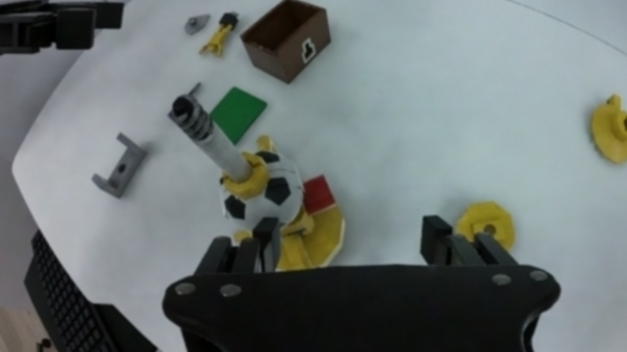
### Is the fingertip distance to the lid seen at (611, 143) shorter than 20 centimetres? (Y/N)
N

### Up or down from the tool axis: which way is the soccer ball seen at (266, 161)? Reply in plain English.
To aim directly at the soccer ball seen at (266, 161), the end effector must shift, in its own frame, up.

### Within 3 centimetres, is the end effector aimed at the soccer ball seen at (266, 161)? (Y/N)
N

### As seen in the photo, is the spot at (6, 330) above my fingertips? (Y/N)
N.

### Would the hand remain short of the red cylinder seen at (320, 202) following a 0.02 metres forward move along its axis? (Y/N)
Y

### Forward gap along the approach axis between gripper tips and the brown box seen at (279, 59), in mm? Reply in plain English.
Only counting the approach direction, the brown box seen at (279, 59) is forward of the fingertip plane by 159 millimetres.

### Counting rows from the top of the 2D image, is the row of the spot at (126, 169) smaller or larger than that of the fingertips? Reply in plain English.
The row number is smaller for the spot at (126, 169).

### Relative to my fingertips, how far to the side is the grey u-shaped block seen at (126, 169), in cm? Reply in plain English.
Relative to the jaws, the side-to-side position of the grey u-shaped block seen at (126, 169) is 23.7 centimetres to the left.

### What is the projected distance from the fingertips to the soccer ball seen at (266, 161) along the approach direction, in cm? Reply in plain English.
Along where the gripper points, the separation between its tips and the soccer ball seen at (266, 161) is 1.6 centimetres.

